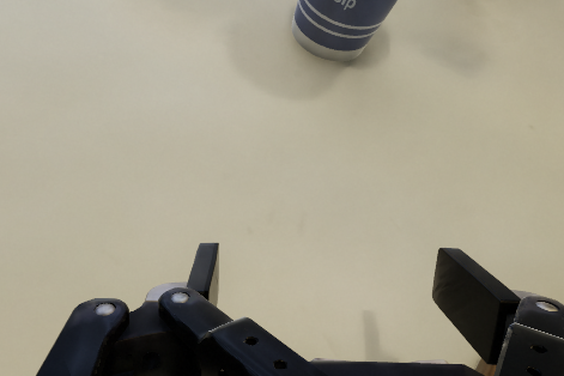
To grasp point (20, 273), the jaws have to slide left.
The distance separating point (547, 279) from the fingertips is 18.5 cm.
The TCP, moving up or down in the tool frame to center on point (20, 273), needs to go 2.3 cm down.
